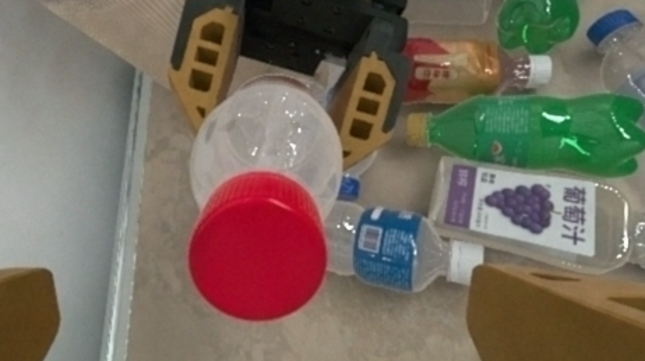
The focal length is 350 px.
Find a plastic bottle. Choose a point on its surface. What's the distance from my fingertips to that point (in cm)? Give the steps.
Where the fingertips would meet: pixel (258, 294), depth ≈ 7.0 cm
Plastic bottle: pixel (563, 204), depth ≈ 25.3 cm
Ahead = object depth - fingertip depth = 25.3 - 7.0 = 18.3 cm
Right of the fingertips ≈ 20.5 cm
Down from the fingertips ≈ 1.9 cm
Distance = √(ahead² + right² + down²) = √(18.3² + 20.5² + 1.9²) = 27.5 cm
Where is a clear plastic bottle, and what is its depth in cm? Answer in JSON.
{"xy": [264, 127], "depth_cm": 11.0}
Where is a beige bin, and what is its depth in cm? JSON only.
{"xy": [152, 32], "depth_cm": 36.8}
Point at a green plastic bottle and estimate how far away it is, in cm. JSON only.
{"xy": [532, 2], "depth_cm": 30.6}
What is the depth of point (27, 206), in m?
0.43
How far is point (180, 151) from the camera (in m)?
0.49
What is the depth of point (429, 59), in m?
0.32
